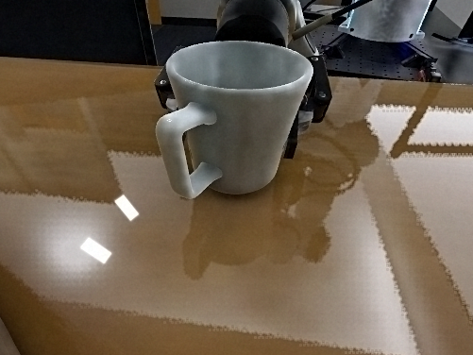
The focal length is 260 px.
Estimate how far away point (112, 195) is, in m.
0.206
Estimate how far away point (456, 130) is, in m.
0.284
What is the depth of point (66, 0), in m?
0.523
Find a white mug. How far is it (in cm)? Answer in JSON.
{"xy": [239, 101], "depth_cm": 13.8}
